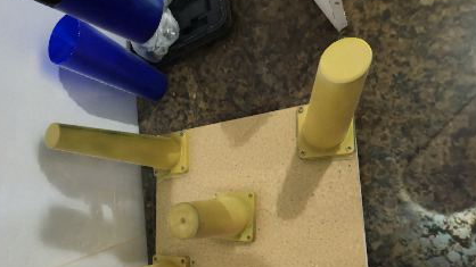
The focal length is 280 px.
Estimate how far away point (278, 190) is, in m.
0.341
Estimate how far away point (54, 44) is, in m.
0.359
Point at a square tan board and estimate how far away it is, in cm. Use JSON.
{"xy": [301, 161], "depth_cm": 33.2}
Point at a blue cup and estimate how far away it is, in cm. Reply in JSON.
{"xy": [91, 59], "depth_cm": 34.7}
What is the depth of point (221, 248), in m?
0.368
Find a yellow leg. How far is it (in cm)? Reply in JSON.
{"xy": [234, 215], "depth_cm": 28.7}
